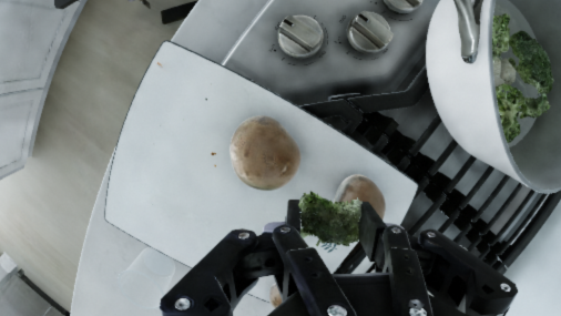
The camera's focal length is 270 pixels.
1. Say how far the tool tip is from the hob grate at (409,97).
(A) 15.2 cm (B) 8.3 cm
(A) 15.2 cm
2. Which direction, up or down in its own view, must the hand go to point right at the white pot at (550,151)?
(A) up (B) down
(A) up
3. what sideways move puts the gripper in line with the white pot at (550,151)?
(A) right 25.8 cm (B) left 25.8 cm
(A) right 25.8 cm
4. Determine the axial distance between the fingertips and the brown mushroom at (254,140).
(A) 1.9 cm (B) 3.9 cm
(B) 3.9 cm
